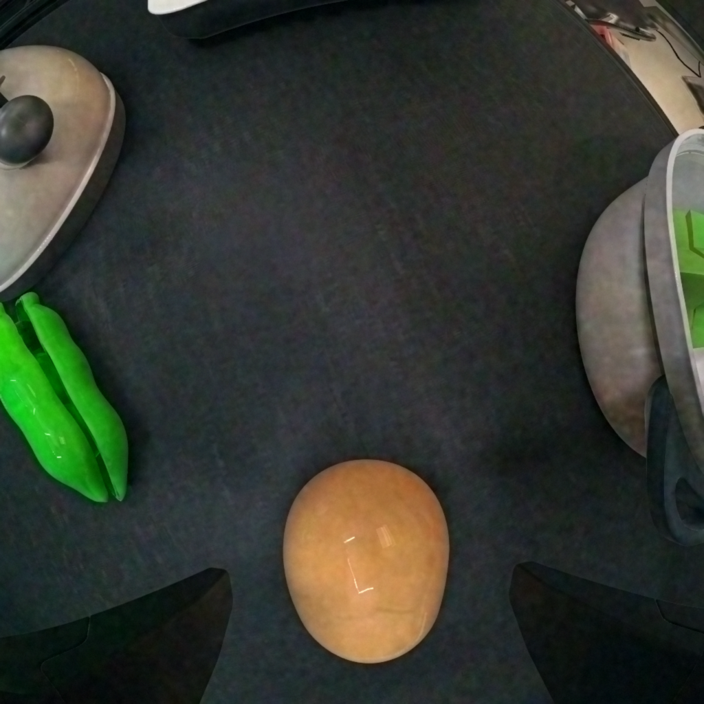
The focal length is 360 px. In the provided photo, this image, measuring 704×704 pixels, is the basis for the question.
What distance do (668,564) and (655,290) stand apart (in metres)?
0.142

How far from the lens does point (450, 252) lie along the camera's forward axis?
112 mm

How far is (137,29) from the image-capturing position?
4.90 inches

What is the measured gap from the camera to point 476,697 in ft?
0.318

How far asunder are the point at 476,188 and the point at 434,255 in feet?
0.105

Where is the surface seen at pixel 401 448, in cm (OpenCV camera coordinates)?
(1.5, 2.9, 10.7)

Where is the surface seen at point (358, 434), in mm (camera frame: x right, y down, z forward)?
(2, 25, 107)

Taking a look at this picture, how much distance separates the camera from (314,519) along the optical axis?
7.1 cm

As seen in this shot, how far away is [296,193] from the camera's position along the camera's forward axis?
4.47 inches

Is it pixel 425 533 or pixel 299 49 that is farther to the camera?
pixel 299 49

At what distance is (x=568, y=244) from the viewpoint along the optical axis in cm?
11.3

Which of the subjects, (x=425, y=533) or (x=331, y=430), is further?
(x=331, y=430)

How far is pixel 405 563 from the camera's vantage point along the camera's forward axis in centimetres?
6.5

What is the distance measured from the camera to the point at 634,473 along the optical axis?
0.106 meters

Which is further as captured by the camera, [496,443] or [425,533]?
[496,443]

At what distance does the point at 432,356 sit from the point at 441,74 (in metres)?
0.120

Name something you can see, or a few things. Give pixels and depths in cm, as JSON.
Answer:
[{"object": "green beans", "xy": [65, 352], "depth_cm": 9.1}, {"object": "oval toy food", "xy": [394, 526], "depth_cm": 6.7}]

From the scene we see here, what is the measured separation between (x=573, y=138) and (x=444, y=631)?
0.203m
